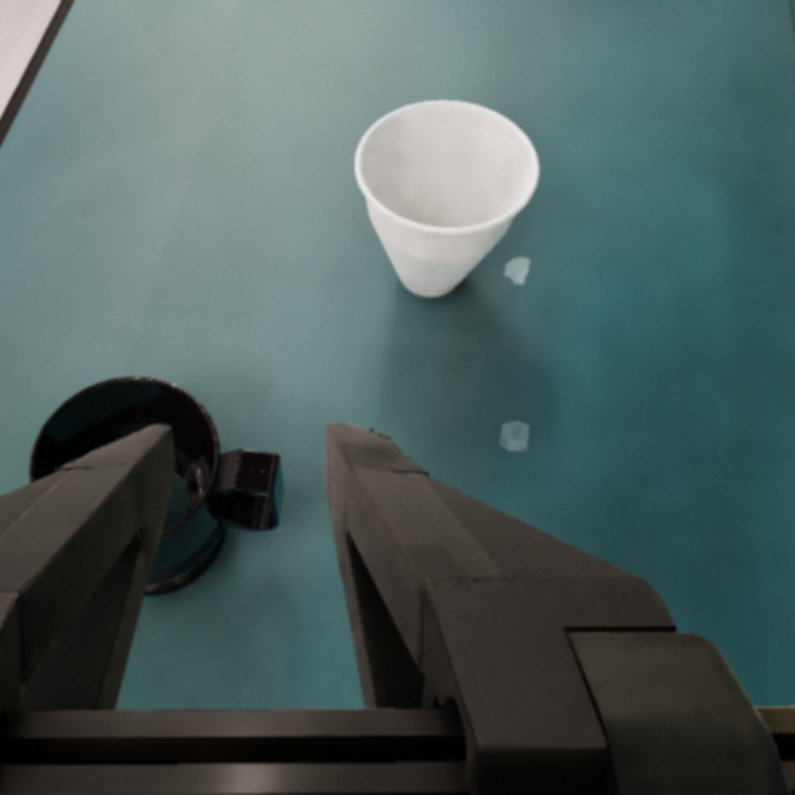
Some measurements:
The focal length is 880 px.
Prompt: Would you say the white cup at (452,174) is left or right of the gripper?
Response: right

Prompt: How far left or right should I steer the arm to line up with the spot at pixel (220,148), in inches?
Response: left: 1.0

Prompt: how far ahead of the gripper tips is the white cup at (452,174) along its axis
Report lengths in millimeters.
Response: 292

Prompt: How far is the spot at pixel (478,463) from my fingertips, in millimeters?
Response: 256

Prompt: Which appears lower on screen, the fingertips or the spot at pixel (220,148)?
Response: the fingertips

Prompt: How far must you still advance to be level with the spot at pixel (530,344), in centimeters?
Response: 24.5

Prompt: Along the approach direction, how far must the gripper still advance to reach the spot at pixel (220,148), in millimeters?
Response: 377

